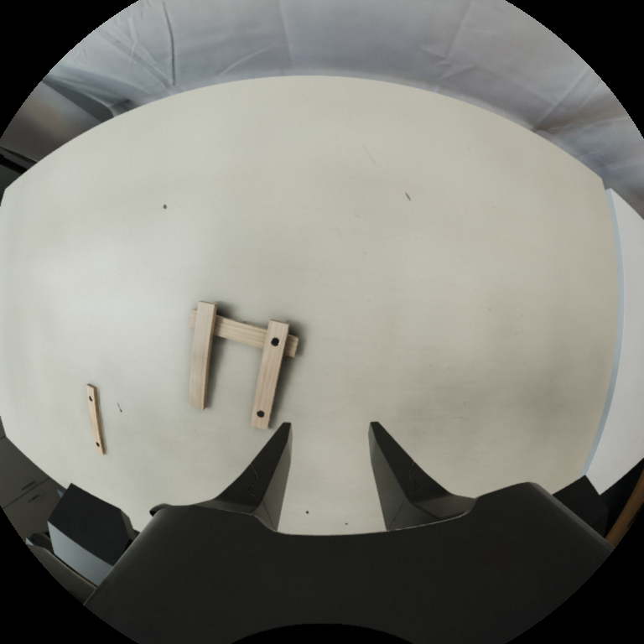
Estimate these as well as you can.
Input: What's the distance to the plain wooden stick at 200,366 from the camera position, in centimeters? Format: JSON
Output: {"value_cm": 22.4}
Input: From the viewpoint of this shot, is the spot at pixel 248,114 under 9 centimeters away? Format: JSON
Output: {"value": false}
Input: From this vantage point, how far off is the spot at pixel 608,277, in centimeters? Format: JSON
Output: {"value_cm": 22.7}
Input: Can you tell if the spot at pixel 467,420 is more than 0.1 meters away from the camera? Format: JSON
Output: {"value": true}
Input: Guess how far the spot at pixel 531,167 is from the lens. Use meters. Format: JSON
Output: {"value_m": 0.220}
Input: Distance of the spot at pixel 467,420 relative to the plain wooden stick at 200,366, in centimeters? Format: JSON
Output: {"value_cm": 28.7}
